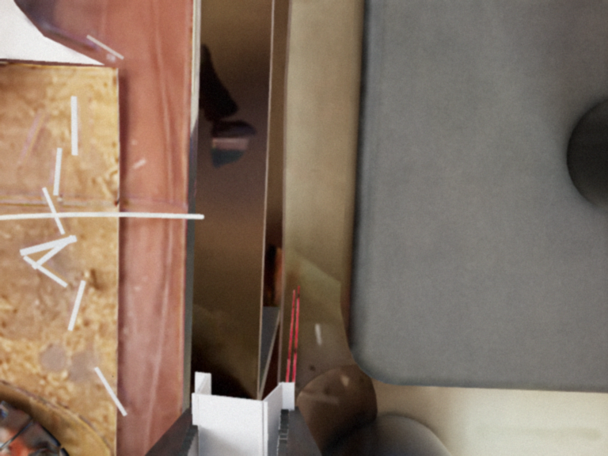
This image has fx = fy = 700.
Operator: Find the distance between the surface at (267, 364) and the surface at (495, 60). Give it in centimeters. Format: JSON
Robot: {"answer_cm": 42}
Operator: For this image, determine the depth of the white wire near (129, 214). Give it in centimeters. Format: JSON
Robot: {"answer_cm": 25}
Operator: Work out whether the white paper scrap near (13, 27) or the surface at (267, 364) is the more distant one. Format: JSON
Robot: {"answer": "surface at (267, 364)"}
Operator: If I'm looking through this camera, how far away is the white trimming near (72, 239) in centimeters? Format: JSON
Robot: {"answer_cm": 25}
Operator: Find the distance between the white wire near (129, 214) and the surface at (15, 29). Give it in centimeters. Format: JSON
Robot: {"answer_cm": 8}
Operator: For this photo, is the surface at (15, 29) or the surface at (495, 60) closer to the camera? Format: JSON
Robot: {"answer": "surface at (15, 29)"}
